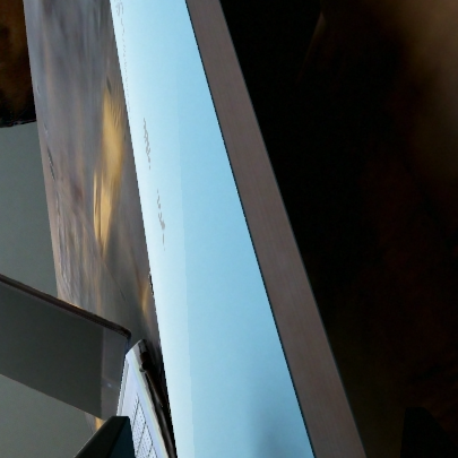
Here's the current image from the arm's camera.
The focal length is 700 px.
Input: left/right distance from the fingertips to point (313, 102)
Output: It's 1.2 centimeters to the right.
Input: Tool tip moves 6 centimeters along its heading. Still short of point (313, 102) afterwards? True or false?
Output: true
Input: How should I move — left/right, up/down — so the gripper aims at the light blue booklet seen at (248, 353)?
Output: You'd go 0.3 centimeters to the left and 1.1 centimeters up.
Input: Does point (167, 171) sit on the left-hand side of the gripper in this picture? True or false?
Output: true
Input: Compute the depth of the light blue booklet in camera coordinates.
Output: 11.4 centimeters or so.
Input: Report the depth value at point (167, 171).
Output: I'd estimate 19.1 centimeters.
